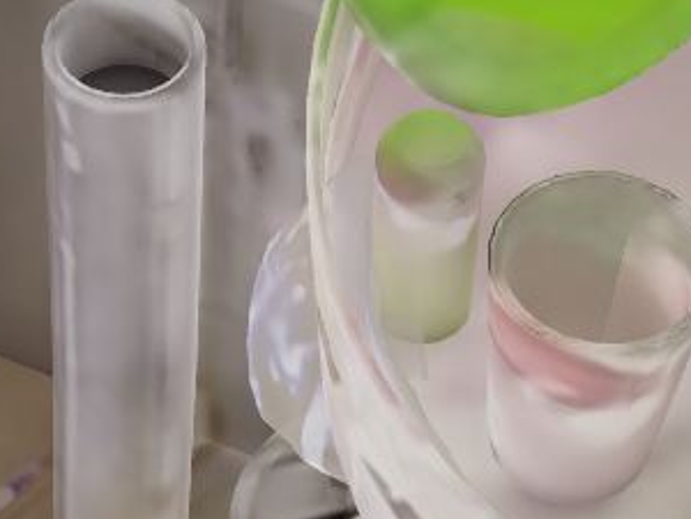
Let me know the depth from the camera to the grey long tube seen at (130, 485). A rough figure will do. 93 cm or so.
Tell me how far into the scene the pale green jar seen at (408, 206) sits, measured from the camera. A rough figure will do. Looks like 69 cm.
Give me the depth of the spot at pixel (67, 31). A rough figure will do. I'd say 82 cm.
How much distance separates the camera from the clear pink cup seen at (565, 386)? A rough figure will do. I'd say 66 cm.
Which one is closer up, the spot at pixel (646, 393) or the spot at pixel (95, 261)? The spot at pixel (646, 393) is nearer.
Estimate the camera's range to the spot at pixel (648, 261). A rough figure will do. Roughly 69 cm from the viewpoint.
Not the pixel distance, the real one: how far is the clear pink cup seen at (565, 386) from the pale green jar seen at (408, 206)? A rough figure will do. It's about 6 cm.
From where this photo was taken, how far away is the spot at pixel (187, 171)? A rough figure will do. Its depth is about 83 cm.
